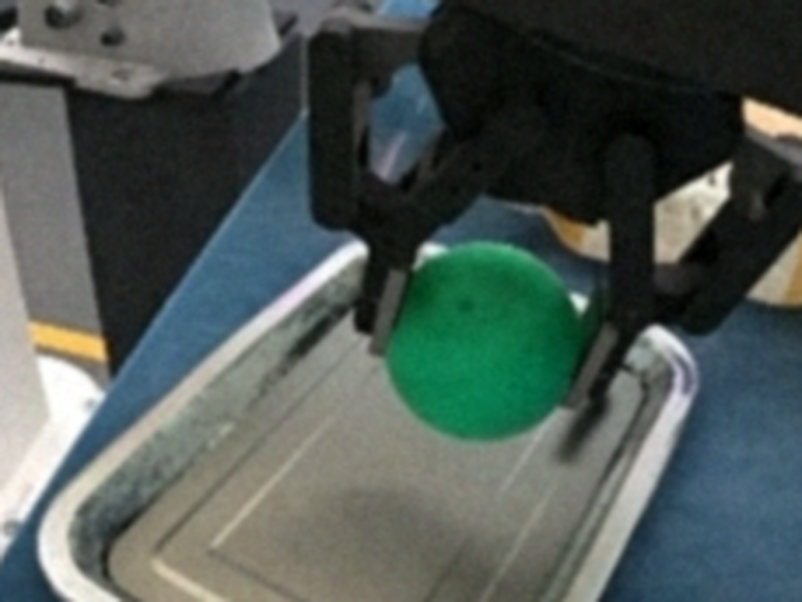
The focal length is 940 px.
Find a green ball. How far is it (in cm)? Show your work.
Position in the image: (474, 313)
Opposite edges: (452, 437), (521, 250)
Size in the image = √((521 − 452)² + (437 − 250)²) = 199 px
Real size ≈ 5.9 cm
Distance from the camera = focal length × real size / size in the image = 940 × 5.9 / 199 = 27.9 cm
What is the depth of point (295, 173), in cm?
54.4
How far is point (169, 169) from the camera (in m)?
0.671
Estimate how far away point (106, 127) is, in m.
0.661
